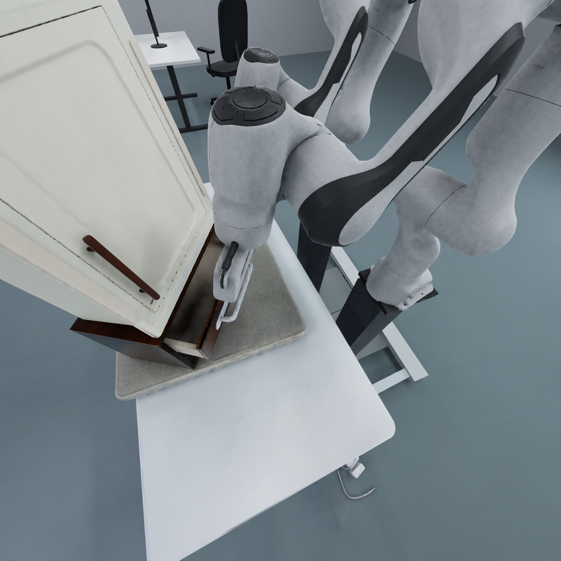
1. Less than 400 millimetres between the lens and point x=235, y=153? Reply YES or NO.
YES
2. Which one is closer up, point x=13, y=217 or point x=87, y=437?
point x=13, y=217
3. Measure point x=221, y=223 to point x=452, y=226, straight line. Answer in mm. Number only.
450
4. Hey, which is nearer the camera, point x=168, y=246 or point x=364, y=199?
point x=364, y=199
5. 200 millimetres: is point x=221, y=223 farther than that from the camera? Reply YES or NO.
YES
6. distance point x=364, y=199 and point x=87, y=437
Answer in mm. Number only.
1810
